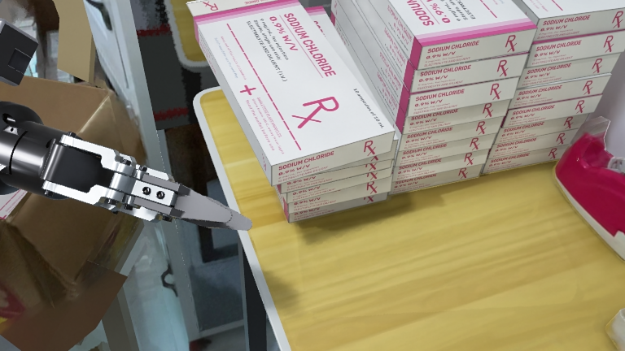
Checking: how far is the stacked medication box located at [353, 37] from my camera right now, in inches? No need to be exact.
approximately 24 inches
Checking: how far is point [3, 207] from my camera right now, in inches? No need to be exact.
approximately 34 inches
Checking: how far is point [575, 126] from my camera right now, in inches? No need to be exact.
approximately 24 inches
Checking: how far is point [609, 37] from my camera right now, in inches? No need to be exact.
approximately 21 inches
Checking: how far is point [406, 11] from my camera right now, in inches? No need to be exact.
approximately 20 inches
Checking: how far is point [286, 141] from my camera right now, in inches? No need to be exact.
approximately 18 inches
Compute the depth of point [80, 166] in camera coordinates. Report lengths in inches. No need to be exact.
approximately 15 inches
If I'm looking through this camera, how far away is point [294, 93], in inches? No need to be exact.
approximately 20 inches
